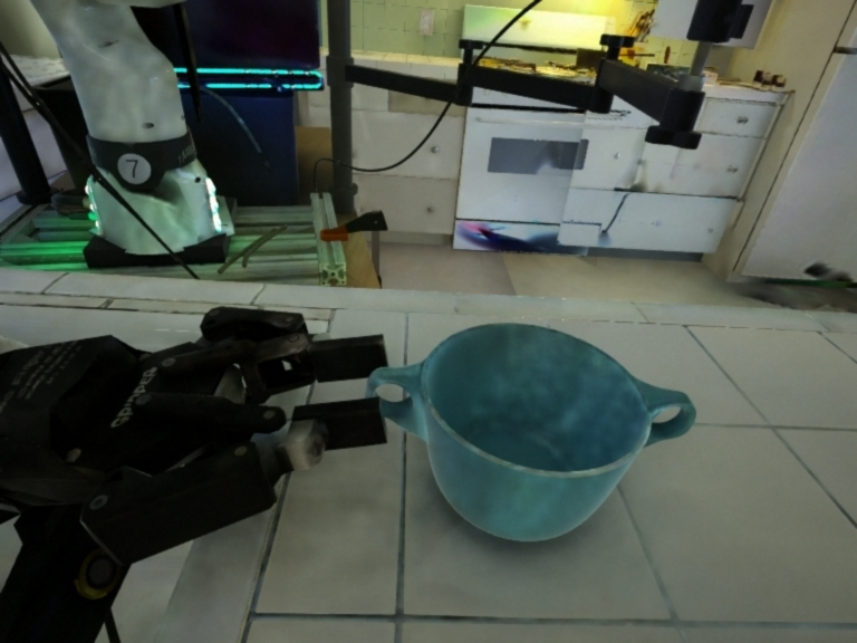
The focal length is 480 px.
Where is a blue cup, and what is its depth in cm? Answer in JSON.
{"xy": [509, 470], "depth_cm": 17.1}
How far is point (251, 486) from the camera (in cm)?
17.6
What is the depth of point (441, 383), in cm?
23.8
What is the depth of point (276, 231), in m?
0.74
